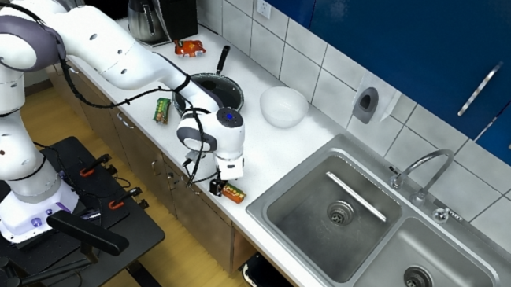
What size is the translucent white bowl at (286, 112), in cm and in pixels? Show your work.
Physical size ≈ 20.0 cm
Opposite edges: (260, 107), (308, 107)
Size in pixels = 308 − 260 = 48 px
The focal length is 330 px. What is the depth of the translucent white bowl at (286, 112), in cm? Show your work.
Distance from the camera = focal length × physical size / size in pixels = 330 × 20.0 / 48 = 137.5 cm
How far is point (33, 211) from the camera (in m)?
0.98
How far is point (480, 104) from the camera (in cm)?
62.8
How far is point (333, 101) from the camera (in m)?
1.40
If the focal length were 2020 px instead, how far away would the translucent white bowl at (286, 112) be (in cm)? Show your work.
Distance from the camera = focal length × physical size / size in pixels = 2020 × 20.0 / 48 = 841.7 cm
